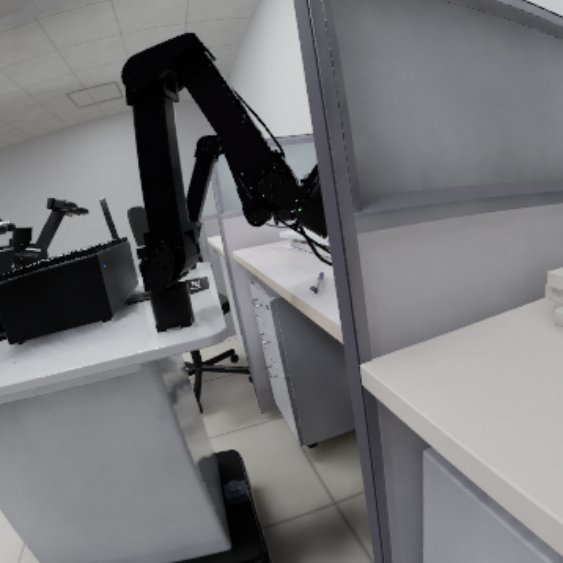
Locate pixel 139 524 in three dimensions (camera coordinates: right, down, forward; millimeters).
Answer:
(-341, 534, 713)

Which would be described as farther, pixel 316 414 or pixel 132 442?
pixel 316 414

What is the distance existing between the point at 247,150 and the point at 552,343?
426 millimetres

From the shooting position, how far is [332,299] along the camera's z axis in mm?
611

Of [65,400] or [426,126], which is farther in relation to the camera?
[65,400]

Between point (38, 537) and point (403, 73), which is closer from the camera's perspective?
point (403, 73)

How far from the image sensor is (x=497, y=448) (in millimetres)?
201

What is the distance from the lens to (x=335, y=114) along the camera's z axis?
1.050 ft

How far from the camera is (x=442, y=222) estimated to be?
14.62 inches

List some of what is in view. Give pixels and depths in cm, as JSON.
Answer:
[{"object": "pedestal drawer", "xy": [293, 415], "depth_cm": 130.3}]

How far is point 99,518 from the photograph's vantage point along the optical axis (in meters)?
0.690

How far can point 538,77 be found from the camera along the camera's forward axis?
15.53 inches

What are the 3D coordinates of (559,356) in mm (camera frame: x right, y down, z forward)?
(255, 67, 286)

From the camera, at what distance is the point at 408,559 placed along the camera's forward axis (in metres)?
0.453

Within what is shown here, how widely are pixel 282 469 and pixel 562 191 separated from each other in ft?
4.136

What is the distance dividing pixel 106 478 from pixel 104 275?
416 millimetres

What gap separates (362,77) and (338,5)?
83mm

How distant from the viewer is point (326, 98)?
31.5 centimetres
